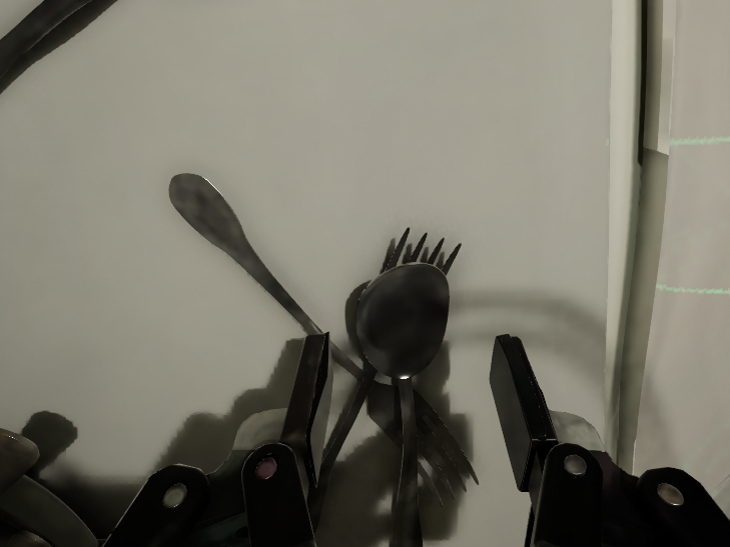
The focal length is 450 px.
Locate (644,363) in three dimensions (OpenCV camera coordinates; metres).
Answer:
(0.134, 0.043, 0.214)

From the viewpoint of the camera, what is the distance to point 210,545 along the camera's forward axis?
0.10 meters

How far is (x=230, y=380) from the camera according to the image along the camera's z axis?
205 millimetres

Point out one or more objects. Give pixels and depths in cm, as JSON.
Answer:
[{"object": "white slab", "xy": [702, 185], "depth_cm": 19.4}]

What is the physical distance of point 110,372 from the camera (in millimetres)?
206

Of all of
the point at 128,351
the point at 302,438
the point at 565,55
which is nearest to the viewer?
the point at 302,438

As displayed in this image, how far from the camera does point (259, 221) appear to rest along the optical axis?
17.3 centimetres

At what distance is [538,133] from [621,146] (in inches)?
2.20

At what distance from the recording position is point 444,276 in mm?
157

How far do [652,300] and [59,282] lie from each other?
10.06 inches

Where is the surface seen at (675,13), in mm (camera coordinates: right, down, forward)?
(117, -98, 155)

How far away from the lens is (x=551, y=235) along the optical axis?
0.17m

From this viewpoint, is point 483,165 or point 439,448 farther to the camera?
point 439,448

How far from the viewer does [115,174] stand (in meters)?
0.17

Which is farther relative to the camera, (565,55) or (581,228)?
(581,228)

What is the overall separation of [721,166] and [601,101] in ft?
0.31

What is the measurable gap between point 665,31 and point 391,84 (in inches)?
4.35

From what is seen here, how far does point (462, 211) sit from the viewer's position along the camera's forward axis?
0.547ft
